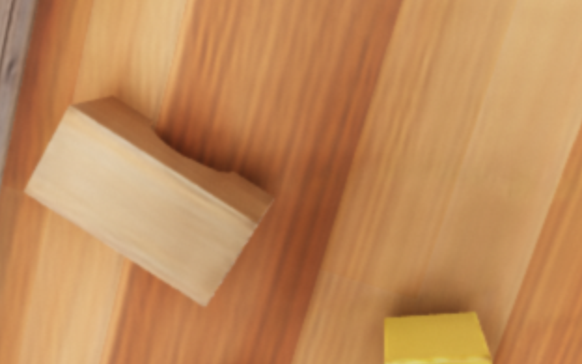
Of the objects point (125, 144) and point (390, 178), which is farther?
point (390, 178)

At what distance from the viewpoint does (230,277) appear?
21.8 cm

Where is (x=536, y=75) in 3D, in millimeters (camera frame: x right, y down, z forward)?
(71, -31, 192)

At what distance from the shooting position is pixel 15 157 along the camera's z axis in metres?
0.220

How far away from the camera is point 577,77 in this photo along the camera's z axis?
19.1 centimetres

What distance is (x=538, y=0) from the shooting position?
188 mm

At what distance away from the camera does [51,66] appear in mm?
211

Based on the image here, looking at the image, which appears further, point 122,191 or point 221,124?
point 221,124

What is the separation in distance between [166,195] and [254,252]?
4.3cm

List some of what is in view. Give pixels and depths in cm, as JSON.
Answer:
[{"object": "yellow cube", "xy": [443, 359], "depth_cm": 18.3}, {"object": "wooden block", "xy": [157, 215], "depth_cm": 18.5}]

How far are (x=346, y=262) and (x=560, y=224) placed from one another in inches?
2.56

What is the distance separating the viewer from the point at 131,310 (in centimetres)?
22.6

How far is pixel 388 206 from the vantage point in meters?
0.206

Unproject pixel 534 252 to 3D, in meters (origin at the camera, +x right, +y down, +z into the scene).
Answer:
(0.073, 0.021, 0.204)

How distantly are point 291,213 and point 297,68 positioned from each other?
1.78 inches

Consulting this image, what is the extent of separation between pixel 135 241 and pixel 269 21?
75 mm

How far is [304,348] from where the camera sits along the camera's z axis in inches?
8.67
